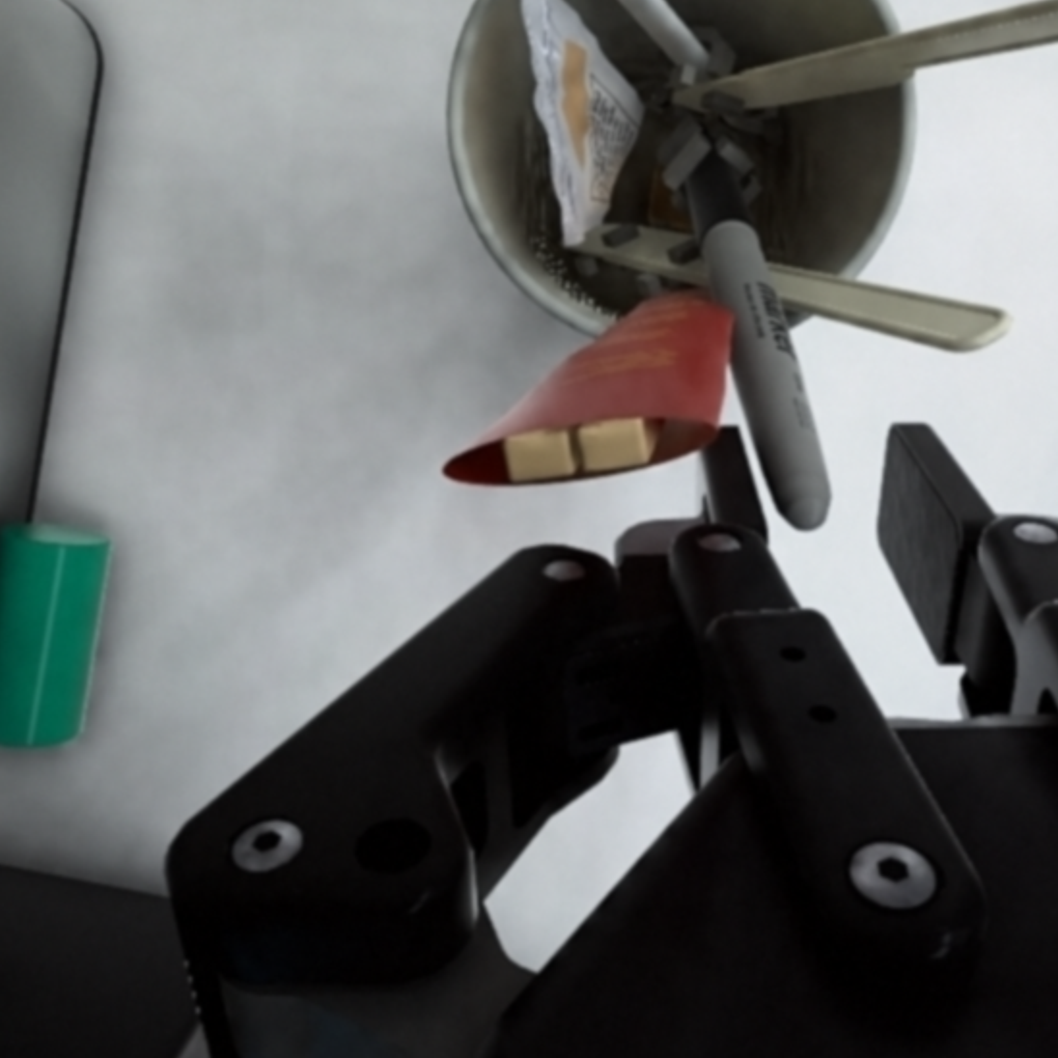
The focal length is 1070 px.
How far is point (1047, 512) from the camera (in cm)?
32.9
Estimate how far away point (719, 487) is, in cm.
14.6
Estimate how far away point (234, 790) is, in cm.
8.8
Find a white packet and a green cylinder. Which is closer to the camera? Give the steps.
White packet: pixel (580, 126), depth ≈ 21.8 cm
Green cylinder: pixel (53, 599), depth ≈ 29.3 cm
Compare the depths: 21.8 < 29.3
Closer: white packet
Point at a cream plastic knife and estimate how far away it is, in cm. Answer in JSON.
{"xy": [889, 313], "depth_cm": 18.3}
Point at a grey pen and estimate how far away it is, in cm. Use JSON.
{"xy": [750, 363], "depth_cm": 17.6}
